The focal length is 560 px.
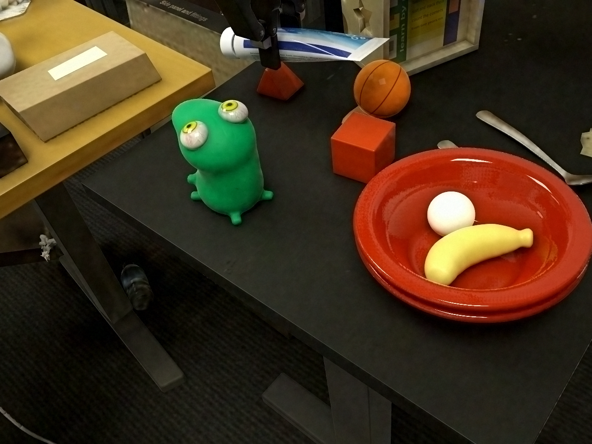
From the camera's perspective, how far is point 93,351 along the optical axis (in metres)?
1.328

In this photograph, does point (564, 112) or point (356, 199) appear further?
point (564, 112)

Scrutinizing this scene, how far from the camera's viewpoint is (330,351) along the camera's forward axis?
44.5 cm

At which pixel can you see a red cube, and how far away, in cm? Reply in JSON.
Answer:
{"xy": [364, 146], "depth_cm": 53.0}

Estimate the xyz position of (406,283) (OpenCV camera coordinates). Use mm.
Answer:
(78, 44, 399)

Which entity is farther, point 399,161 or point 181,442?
point 181,442

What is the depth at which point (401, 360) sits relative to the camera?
42.7 cm

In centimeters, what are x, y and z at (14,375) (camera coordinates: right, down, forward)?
(-65.5, 35.7, 130.8)

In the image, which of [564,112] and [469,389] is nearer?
[469,389]

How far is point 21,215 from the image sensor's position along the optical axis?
5.342 feet

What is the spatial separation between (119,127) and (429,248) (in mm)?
374

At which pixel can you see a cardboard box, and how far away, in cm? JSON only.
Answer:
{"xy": [94, 69], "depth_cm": 64.5}

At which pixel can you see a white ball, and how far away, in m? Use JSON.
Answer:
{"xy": [456, 216], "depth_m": 0.462}

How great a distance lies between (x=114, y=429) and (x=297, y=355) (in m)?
0.417

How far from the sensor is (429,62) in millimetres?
683

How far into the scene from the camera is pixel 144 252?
60.13 inches

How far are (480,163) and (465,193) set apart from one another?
2.9 centimetres

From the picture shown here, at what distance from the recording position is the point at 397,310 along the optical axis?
0.457 m

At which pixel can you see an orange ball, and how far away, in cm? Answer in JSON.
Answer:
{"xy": [388, 95], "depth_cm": 58.8}

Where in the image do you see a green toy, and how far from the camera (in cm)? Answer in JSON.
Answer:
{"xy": [228, 177], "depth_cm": 50.4}

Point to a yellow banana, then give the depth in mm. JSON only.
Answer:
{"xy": [496, 239], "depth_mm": 445}

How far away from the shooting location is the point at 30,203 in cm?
166.1

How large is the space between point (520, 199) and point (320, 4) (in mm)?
737
